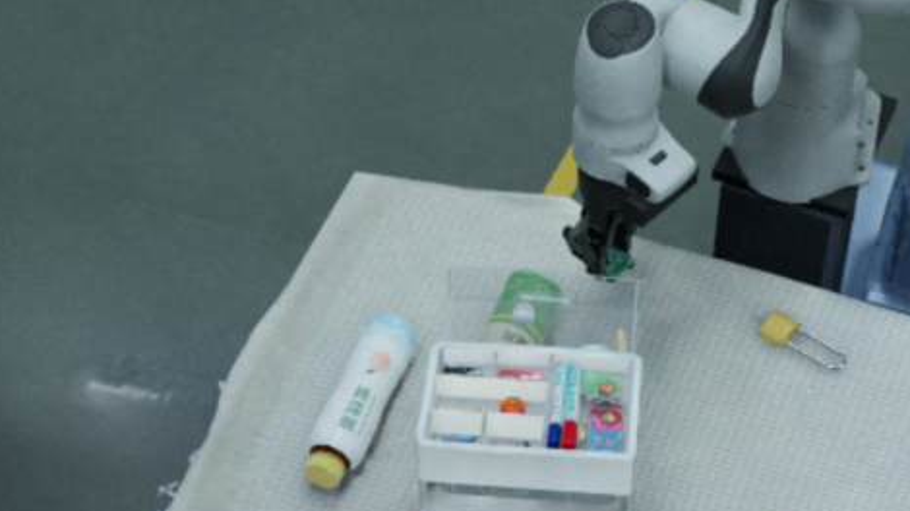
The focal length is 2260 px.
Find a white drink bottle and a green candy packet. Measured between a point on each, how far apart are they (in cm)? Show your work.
White drink bottle: pixel (345, 426), depth ≈ 242.3 cm
Green candy packet: pixel (599, 391), depth ≈ 226.1 cm
Difference across the image ≈ 26.8 cm
Depth difference = 242.3 − 226.1 = 16.2 cm
Straight-line distance = √(difference across the image² + depth difference²) = √(26.8² + 16.2²) = 31.3 cm
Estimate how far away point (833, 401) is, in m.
2.520
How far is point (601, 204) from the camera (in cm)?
237.5
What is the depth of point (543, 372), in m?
2.304
